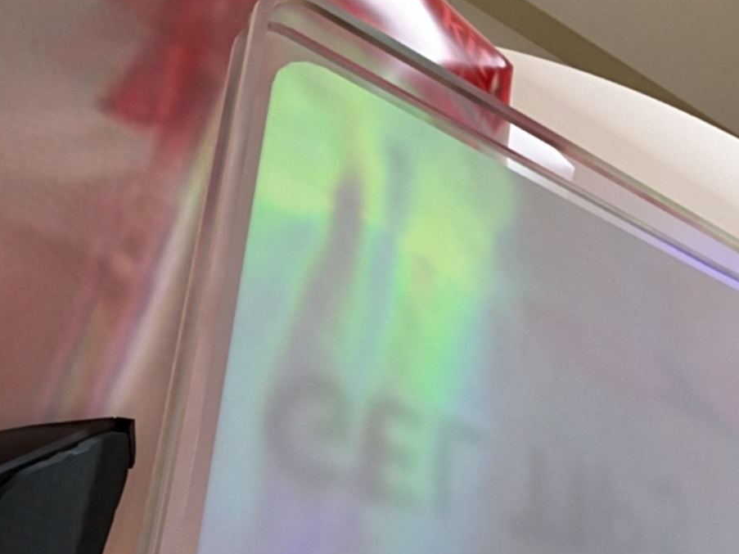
How far left or right should I steer the arm to line up with the surface at (x=734, y=448)? (Unit: cm)
Right 3.2 cm.
How far left or right should I steer the arm to line up with the surface at (x=196, y=6)? (Unit: cm)
Left 4.1 cm.
How far left or right should I steer the arm to line up with the surface at (x=457, y=398)? (Unit: cm)
Left 0.9 cm.
What's the along-axis gap between the gripper tips and the surface at (x=734, y=448)? (Unit: cm)
4.1 cm.
Does the TCP fall short of the surface at (x=196, y=6) after 2 cm along its heading?
Yes.
How far should I advance the hand so its fingertips are level with the surface at (x=457, y=398)? (Unit: cm)
1.3 cm.
